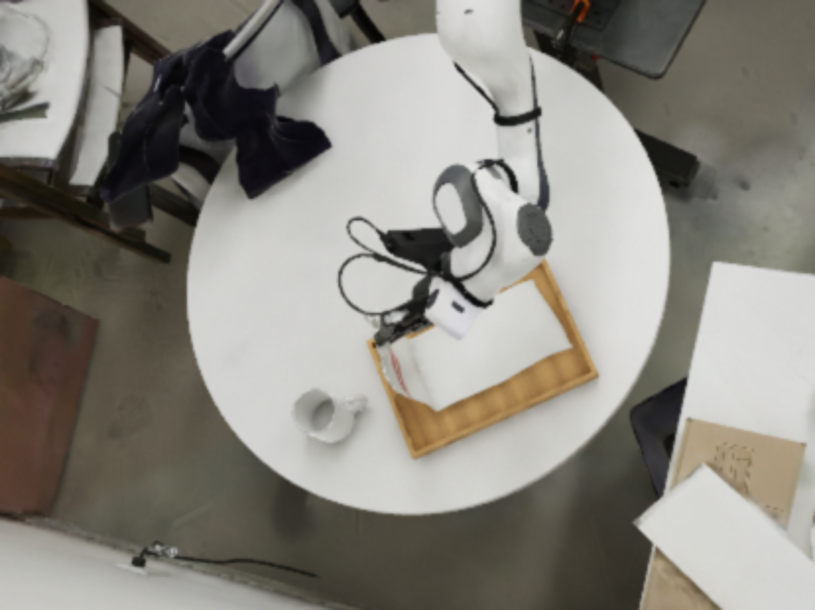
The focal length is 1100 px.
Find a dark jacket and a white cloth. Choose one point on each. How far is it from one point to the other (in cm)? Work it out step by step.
Dark jacket: at (227, 105), depth ≈ 187.1 cm
White cloth: at (469, 370), depth ≈ 190.0 cm
Difference in the image plane ≈ 61.3 cm
Depth difference = 190.0 - 187.1 = 2.9 cm
Distance = √(difference in the image plane² + depth difference²) = √(61.3² + 2.9²) = 61.4 cm
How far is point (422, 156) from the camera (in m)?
2.046
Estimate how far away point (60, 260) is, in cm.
310.9
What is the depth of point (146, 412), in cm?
293.0
